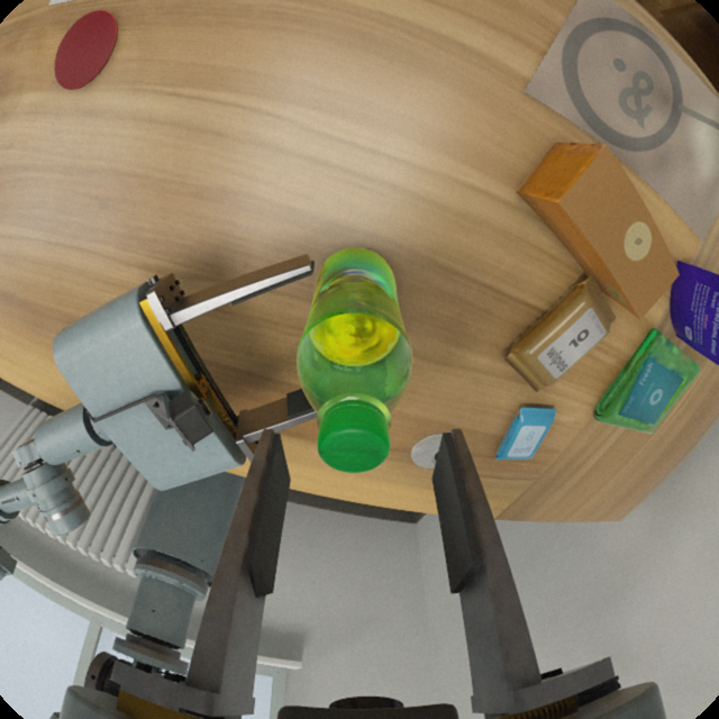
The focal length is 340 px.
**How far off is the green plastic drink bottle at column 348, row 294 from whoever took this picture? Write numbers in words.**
one hundred eighty-five millimetres

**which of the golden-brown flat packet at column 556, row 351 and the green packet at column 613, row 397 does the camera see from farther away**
the green packet

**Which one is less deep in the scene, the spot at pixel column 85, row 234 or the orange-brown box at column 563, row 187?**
the orange-brown box at column 563, row 187

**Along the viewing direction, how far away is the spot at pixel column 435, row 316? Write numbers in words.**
three hundred eighteen millimetres

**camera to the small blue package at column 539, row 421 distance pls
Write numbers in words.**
three hundred seventy-two millimetres

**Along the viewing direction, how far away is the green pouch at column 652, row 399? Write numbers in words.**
three hundred forty-three millimetres

